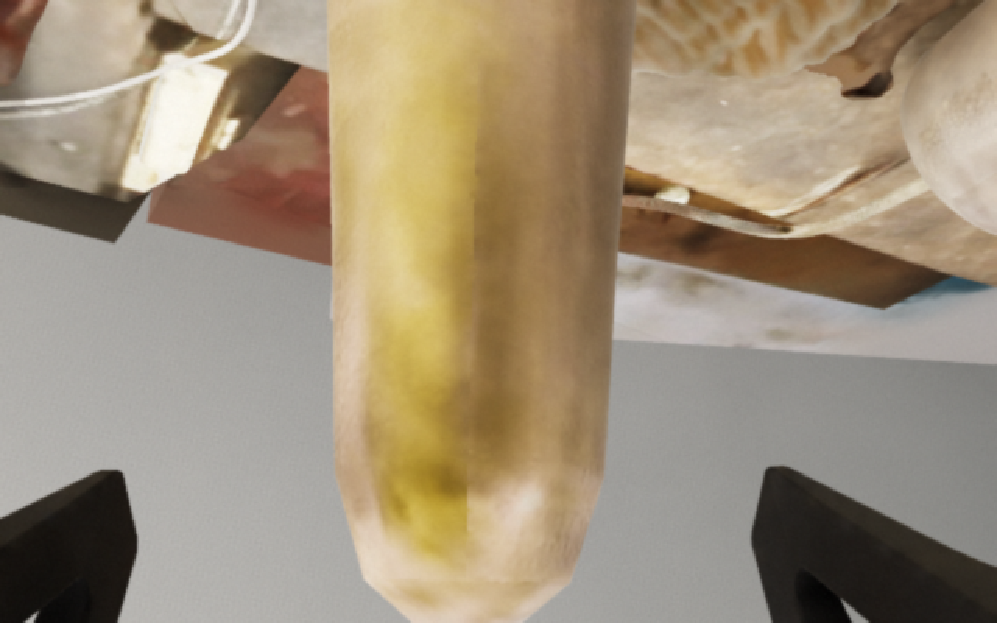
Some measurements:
Question: Is the white cable at (245,25) less than 230 mm from the gripper's fingertips? True or false?
Answer: False.

Question: Which gripper-frame move puts the fingers right at pixel (602,390), in millimeters?
Answer: Right: 25 mm, up: 5 mm, forward: 22 mm.

Question: Could you work out how far sideways the hand needs to shift to line up with pixel (541,457), in millimeters?
Answer: Right: 13 mm.

Question: What is the distance between the camera and pixel (541,457), in millimeters?
Answer: About 121 mm.

Question: Tell me the sideways offset of pixel (541,270) relative to the end effector. Report lengths in millimeters.
Answer: Right: 15 mm.

Question: wrist view, fingers at pixel (541,270), up or down?
Answer: Up.

Question: Along the approach direction, how far is pixel (541,270) past the fingertips, in millimeters?
Answer: About 25 mm.

